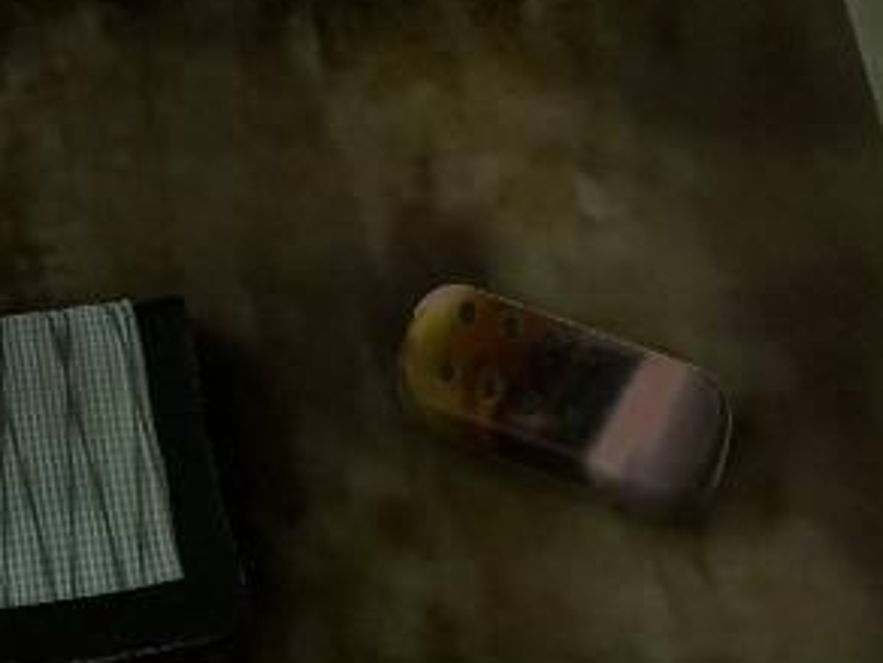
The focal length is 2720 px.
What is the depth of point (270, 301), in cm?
81.0
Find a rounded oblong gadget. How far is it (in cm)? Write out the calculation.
Position in the image: (639, 455)
Edges: (403, 342), (725, 459)
Size in pixels = sqrt((725 - 403)**2 + (459 - 342)**2) = 343 px
Actual size ~ 9.7 cm
Depth = focal length * actual size / size in pixels = 2720 * 9.7 / 343 = 76.9 cm
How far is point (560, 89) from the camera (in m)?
0.842
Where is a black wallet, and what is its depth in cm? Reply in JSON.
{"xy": [58, 582], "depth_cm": 74.3}
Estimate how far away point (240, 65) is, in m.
0.852
